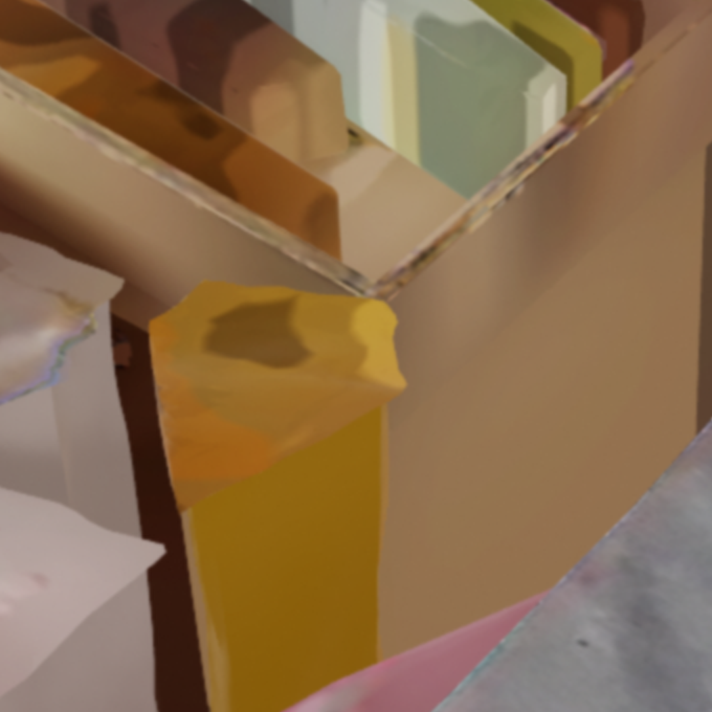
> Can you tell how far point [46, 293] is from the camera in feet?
Somewhere near 4.2 ft.
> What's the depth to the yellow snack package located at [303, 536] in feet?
Around 3.9 ft.
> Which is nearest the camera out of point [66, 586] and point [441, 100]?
Point [66, 586] is nearer the lens.
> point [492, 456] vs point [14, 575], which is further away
Point [492, 456] is deeper.
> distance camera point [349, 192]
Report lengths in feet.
Approximately 4.4 ft.
